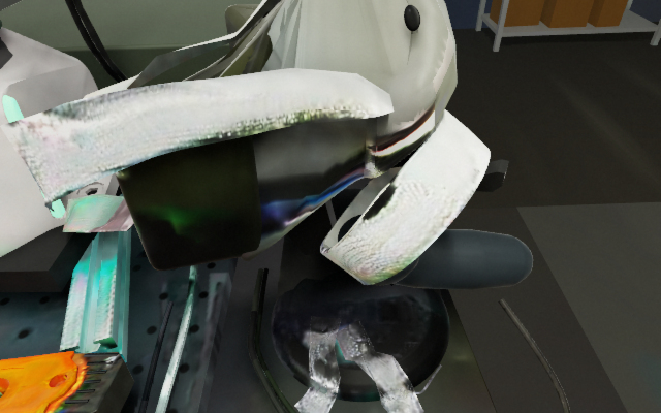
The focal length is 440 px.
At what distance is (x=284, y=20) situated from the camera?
7.28 inches

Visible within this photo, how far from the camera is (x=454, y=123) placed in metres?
0.18

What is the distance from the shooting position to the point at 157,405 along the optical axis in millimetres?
218

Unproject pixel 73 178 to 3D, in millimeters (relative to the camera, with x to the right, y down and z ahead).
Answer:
(-93, -10, 160)

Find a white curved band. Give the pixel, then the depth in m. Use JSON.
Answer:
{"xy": [406, 203], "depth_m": 0.165}

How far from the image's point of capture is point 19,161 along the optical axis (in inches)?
9.73

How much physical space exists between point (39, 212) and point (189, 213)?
144 millimetres

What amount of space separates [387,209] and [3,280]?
226 millimetres

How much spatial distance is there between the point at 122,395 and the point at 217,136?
13.7 cm

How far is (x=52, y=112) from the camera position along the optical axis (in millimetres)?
150

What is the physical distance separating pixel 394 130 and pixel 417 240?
4.3cm

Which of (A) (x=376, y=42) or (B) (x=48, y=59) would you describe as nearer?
(A) (x=376, y=42)

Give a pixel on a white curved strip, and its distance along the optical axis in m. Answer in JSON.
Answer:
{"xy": [356, 77], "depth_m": 0.152}

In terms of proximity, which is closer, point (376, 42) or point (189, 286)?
point (376, 42)

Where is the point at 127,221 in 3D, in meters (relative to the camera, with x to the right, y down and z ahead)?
(-0.102, 0.008, 0.223)

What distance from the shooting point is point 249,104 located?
0.15 m

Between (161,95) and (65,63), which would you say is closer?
(161,95)

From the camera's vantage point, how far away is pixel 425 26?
0.16 metres

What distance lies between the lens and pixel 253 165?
0.570 feet
